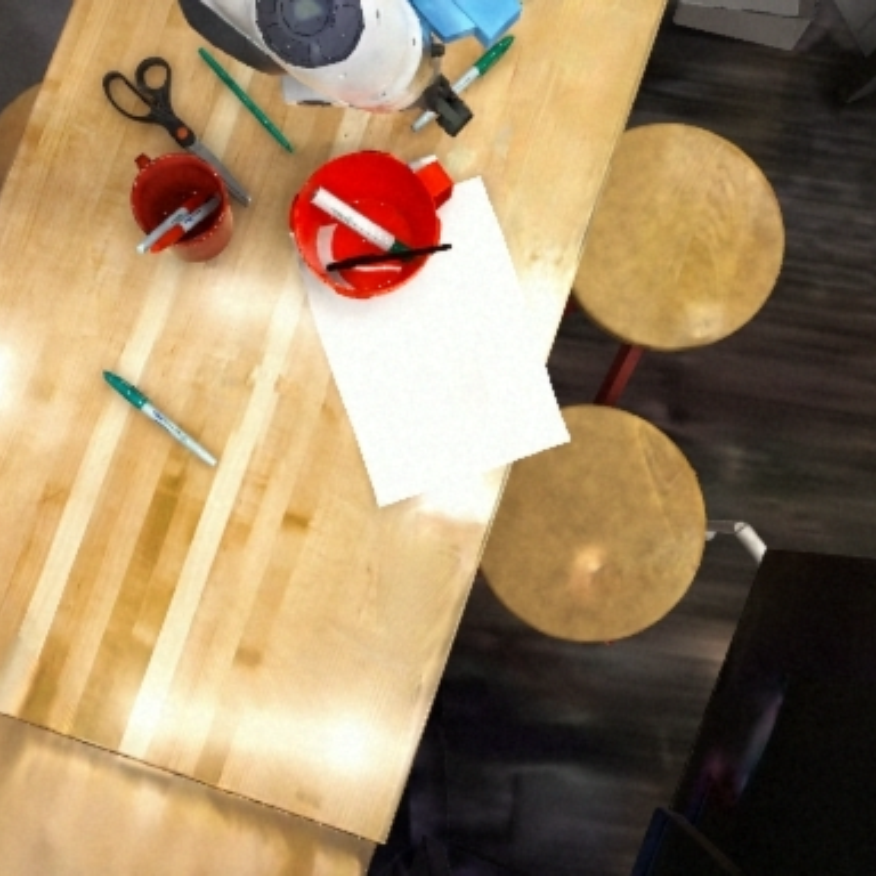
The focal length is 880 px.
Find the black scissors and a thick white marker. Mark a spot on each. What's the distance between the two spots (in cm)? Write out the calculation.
Black scissors: pixel (179, 128), depth ≈ 90.5 cm
Thick white marker: pixel (366, 224), depth ≈ 87.2 cm
Gap in the image plane ≈ 22.1 cm
Depth gap = 90.5 - 87.2 = 3.3 cm
Straight-line distance = √(gap in the image plane² + depth gap²) = √(22.1² + 3.3²) = 22.3 cm
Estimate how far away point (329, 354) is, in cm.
90.2
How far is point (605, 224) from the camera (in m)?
1.259
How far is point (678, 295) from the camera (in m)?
1.255
